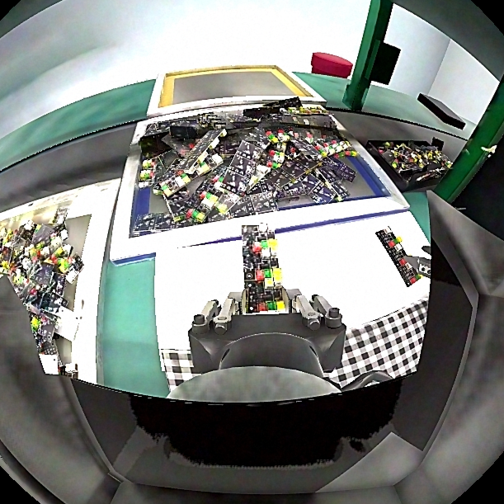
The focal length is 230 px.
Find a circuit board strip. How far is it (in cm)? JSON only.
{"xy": [262, 300], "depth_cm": 22.5}
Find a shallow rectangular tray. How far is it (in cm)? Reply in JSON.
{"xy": [209, 91], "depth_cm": 60.0}
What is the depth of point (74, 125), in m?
0.529
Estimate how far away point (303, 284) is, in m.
0.287
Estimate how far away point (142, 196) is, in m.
0.373
